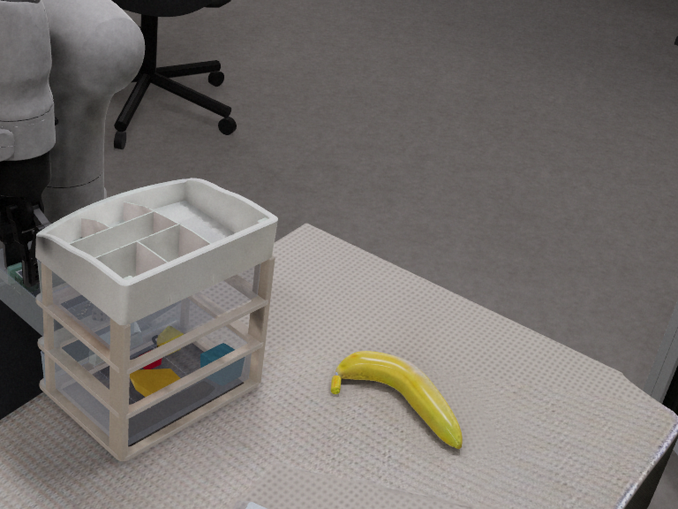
Input: From where this photo was taken, how far away is the yellow banana @ <365, 368>?
(A) 1903 millimeters
(B) 558 millimeters
(C) 1264 millimeters
(D) 840 millimeters
Output: C
Input: Not the pixel distance, the real one: how far is the yellow banana @ <365, 368> from the point at <305, 353>?
(A) 279 millimeters
(B) 158 millimeters
(C) 51 millimeters
(D) 89 millimeters
Output: D
Input: which of the point at <313, 280> and the point at <160, 483> does the camera see from farther away
(A) the point at <313, 280>
(B) the point at <160, 483>
Output: A
